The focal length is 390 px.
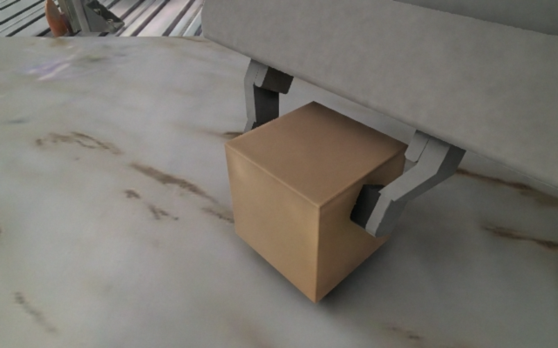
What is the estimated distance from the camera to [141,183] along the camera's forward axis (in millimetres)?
263

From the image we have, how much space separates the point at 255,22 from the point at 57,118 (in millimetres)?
230

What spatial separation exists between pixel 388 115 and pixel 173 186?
0.163m

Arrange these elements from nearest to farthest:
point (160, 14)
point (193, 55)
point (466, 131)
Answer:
point (466, 131) < point (193, 55) < point (160, 14)

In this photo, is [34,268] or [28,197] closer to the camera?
[34,268]

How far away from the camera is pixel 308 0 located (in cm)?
16.7

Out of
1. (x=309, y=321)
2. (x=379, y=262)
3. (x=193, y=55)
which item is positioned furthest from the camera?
(x=193, y=55)

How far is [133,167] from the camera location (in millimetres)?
277

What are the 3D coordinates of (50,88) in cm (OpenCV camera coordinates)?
(-22.1, -8.3, 37.5)

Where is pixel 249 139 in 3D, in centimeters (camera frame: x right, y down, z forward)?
(-1.3, -1.6, 17.8)

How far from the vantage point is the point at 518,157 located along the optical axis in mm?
116

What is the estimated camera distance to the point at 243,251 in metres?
0.216

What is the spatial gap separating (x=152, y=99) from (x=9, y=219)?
159 mm

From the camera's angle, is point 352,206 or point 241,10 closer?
point 352,206

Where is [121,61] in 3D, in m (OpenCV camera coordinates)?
(-0.171, -0.123, 0.423)

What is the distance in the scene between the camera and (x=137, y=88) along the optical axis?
37.2 cm

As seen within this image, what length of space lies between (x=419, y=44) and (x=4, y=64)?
45.5 cm

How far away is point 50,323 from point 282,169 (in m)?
0.135

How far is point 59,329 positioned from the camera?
0.182 m

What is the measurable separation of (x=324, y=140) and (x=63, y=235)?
16.5cm

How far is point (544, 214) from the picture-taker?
234 millimetres

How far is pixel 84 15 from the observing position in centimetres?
48.3

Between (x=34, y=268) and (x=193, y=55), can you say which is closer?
(x=34, y=268)
